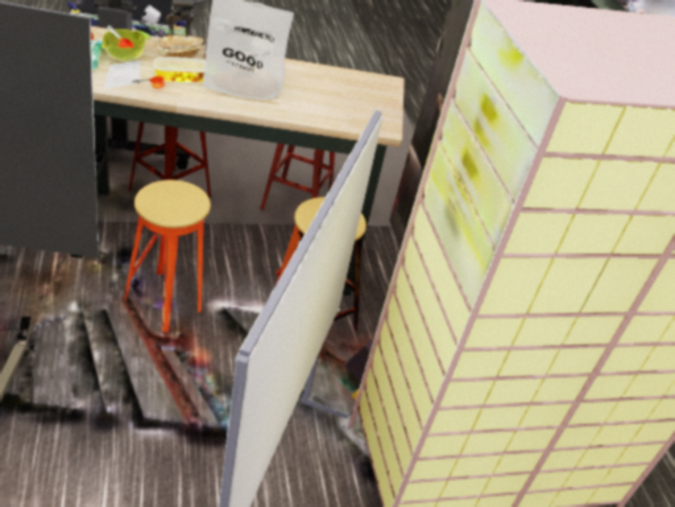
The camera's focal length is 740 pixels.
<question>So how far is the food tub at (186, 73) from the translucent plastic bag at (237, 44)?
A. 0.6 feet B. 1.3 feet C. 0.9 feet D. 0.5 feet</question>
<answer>C. 0.9 feet</answer>
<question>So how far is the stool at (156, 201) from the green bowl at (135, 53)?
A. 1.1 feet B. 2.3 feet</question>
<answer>B. 2.3 feet</answer>
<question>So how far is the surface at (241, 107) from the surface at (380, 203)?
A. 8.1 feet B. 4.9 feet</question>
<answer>B. 4.9 feet</answer>
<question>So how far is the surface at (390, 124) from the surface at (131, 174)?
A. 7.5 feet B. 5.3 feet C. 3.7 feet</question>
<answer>B. 5.3 feet</answer>
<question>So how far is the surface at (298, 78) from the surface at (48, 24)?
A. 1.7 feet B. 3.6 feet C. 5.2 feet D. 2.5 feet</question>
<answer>C. 5.2 feet</answer>
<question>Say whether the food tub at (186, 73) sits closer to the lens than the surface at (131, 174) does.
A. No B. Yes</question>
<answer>B. Yes</answer>
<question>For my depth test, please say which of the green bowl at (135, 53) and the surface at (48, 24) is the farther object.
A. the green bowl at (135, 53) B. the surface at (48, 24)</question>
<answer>A. the green bowl at (135, 53)</answer>
